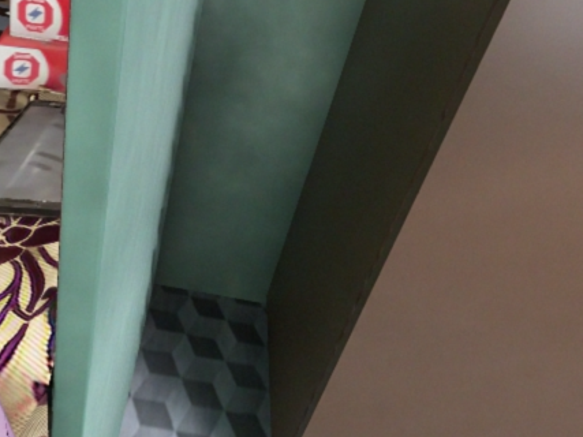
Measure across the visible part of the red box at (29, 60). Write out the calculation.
Physical size ≈ 5.5 cm
Endpoints: (28, 88), (31, 38)
Apparent size = √((31 − 28)² + (88 − 38)²) = 50 px
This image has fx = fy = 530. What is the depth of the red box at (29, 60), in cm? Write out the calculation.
Distance from the camera = focal length × physical size ÷ apparent size = 530 × 5.5 ÷ 50 = 58.3 cm
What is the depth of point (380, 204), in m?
0.673
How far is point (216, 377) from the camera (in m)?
1.134
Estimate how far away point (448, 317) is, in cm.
67.6
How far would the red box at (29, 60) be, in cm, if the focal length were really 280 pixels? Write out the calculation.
Distance from the camera = focal length × physical size ÷ apparent size = 280 × 5.5 ÷ 50 = 30.8 cm
